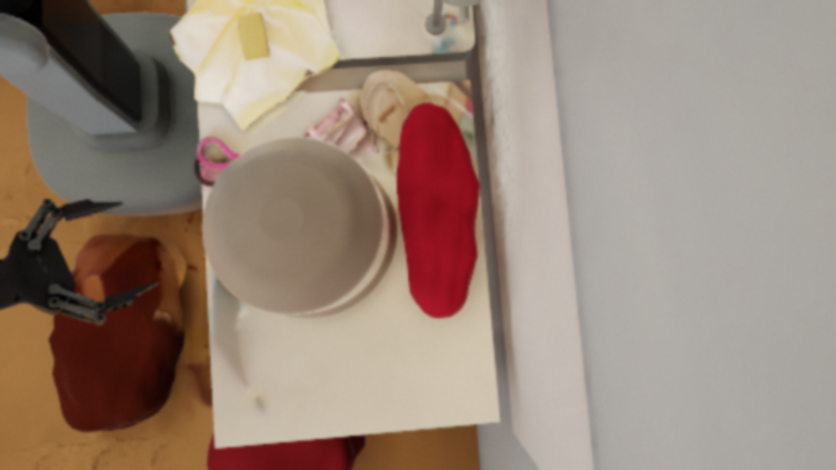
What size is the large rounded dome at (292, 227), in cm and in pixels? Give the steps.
Actual size ≈ 32.0 cm
Endpoints: (202, 227), (396, 227)
Size in pixels = 396 − 202 = 194 px
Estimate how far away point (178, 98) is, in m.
1.373
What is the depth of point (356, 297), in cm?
88.1
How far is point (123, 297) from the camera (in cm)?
57.0
